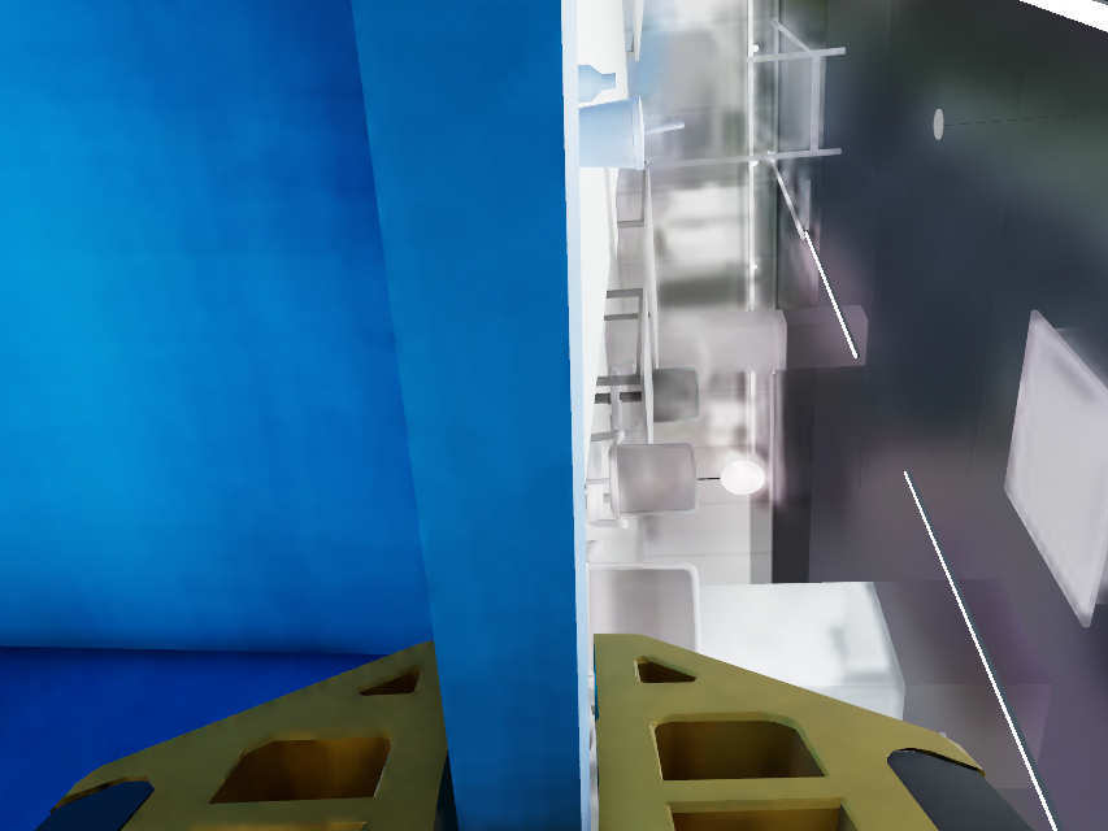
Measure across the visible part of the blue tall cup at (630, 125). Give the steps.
True size: about 8.2 cm
Opposite edges: (630, 98), (632, 167)
Size in the image = sqrt((632 - 630)^2 + (167 - 98)^2) = 69 px
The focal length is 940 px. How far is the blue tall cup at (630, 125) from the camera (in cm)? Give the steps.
Distance = focal length * true size / size in the image = 940 * 8.2 / 69 = 111.7 cm
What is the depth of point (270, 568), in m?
0.22
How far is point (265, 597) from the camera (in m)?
0.23
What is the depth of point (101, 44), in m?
0.16
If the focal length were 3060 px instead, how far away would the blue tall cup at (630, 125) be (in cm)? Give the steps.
Distance = focal length * true size / size in the image = 3060 * 8.2 / 69 = 363.7 cm
